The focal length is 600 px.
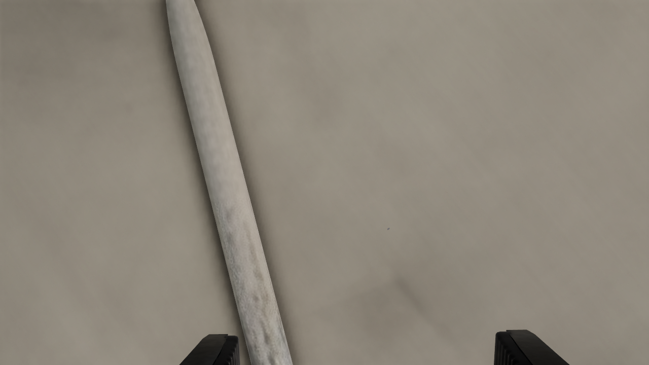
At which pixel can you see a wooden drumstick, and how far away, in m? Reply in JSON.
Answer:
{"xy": [182, 14], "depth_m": 0.226}

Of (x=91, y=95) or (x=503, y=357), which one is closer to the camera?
(x=503, y=357)

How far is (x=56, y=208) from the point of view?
0.764ft

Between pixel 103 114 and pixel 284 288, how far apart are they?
0.10 meters

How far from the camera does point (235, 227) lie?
21.5 cm

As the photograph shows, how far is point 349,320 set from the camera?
22.4cm

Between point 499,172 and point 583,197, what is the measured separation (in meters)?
0.03

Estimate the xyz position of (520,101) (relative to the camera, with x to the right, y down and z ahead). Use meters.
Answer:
(0.076, -0.031, 0.232)

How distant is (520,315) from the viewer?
0.22 meters

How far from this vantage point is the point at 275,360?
0.687 ft

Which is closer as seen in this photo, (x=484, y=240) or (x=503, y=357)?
(x=503, y=357)

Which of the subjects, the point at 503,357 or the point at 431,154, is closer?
the point at 503,357

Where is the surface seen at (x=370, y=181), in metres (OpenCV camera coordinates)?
(0.018, 0.000, 0.230)

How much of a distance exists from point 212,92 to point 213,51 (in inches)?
0.96

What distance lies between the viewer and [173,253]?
0.753 feet

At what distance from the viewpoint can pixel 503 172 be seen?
0.752ft

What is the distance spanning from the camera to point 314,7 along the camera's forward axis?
24.0cm

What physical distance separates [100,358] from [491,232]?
155 millimetres
